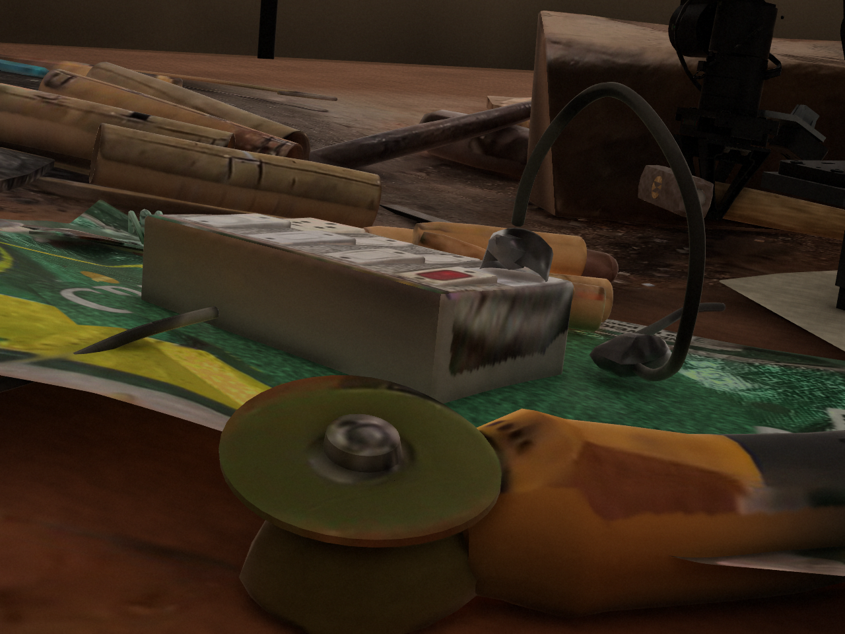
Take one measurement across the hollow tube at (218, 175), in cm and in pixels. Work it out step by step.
True size ≈ 25.3 cm
Edges: (92, 152), (379, 205)
Size in pixels = √((379 - 92)² + (205 - 152)²) = 292 px
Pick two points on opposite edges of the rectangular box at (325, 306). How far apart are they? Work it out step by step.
True size ≈ 23.1 cm
Edges: (141, 296), (569, 320)
Size in pixels = √((569 - 141)² + (320 - 296)²) = 429 px
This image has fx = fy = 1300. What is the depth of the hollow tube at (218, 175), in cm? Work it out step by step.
Distance from the camera = focal length · true size / size in pixels = 1300 · 25.3 / 292 = 112.6 cm
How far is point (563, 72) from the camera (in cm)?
138.9
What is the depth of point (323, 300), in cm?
63.7
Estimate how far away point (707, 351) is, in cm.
88.3
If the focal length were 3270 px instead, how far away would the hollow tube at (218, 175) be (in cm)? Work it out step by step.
Distance from the camera = focal length · true size / size in pixels = 3270 · 25.3 / 292 = 283.3 cm
